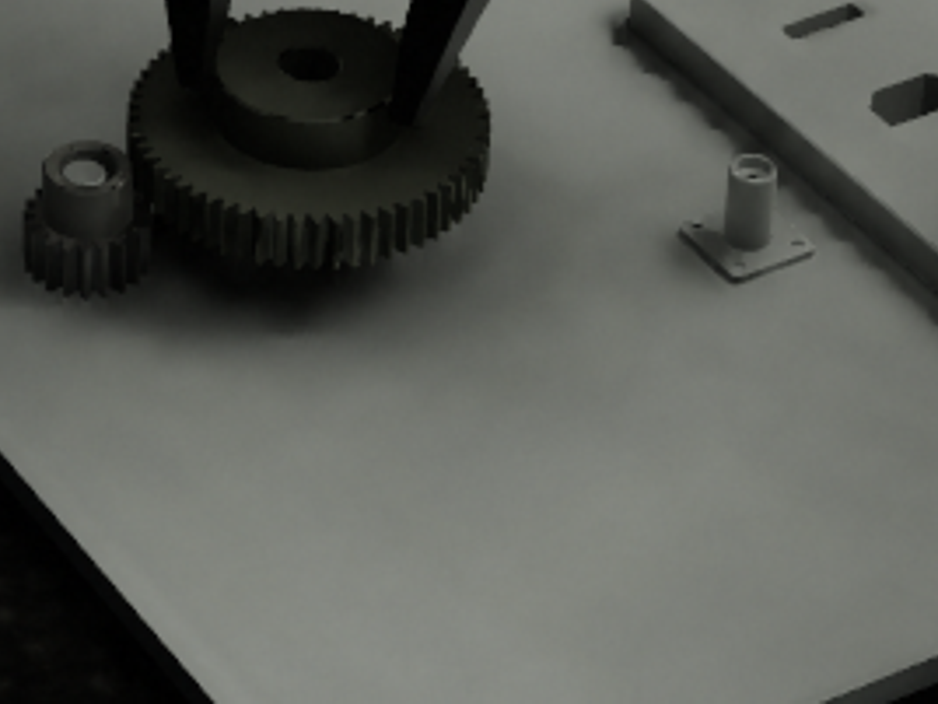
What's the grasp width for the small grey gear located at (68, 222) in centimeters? Something like 2.2 centimetres.
